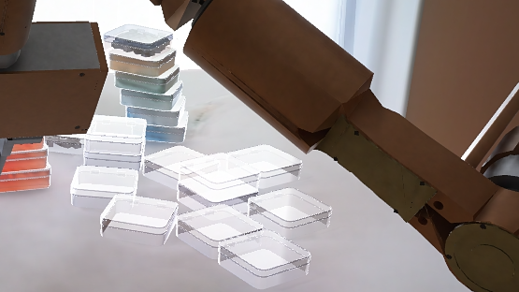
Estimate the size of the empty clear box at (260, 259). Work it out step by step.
Real span ≈ 6.2 cm
Edge pixels: (227, 269), (302, 248)
Span in pixels = sqrt((302 - 227)^2 + (269 - 248)^2) = 78 px
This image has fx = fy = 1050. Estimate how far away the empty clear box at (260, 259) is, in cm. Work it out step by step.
Depth = focal length * real span / span in pixels = 1050 * 6.2 / 78 = 83.5 cm
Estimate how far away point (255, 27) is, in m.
0.572
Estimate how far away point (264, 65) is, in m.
0.572
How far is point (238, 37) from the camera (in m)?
0.574
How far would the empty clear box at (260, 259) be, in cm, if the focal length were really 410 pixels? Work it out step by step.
Depth = focal length * real span / span in pixels = 410 * 6.2 / 78 = 32.6 cm
